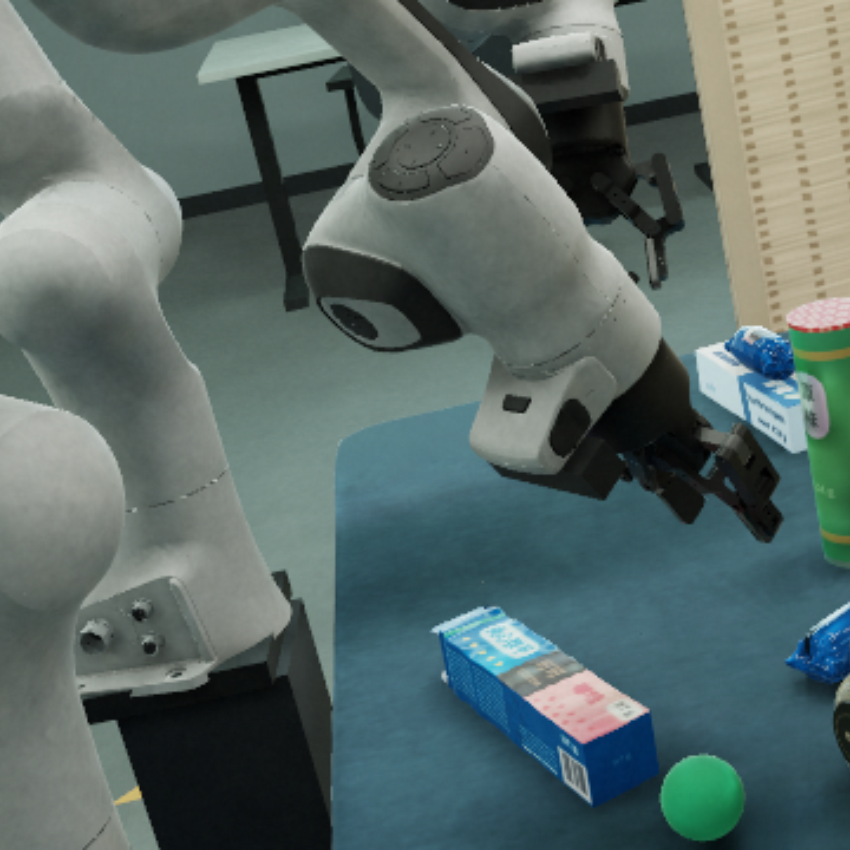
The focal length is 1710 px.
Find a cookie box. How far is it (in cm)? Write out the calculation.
Pixel: (537, 700)
Edge pixels: (512, 741), (577, 661)
Apparent size = √((577 - 512)² + (741 - 661)²) = 103 px
Physical size ≈ 7.3 cm
Distance = focal length × physical size / apparent size = 1710 × 7.3 / 103 = 121.2 cm
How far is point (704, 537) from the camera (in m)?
1.460
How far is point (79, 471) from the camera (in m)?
0.775
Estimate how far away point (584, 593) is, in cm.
139.9
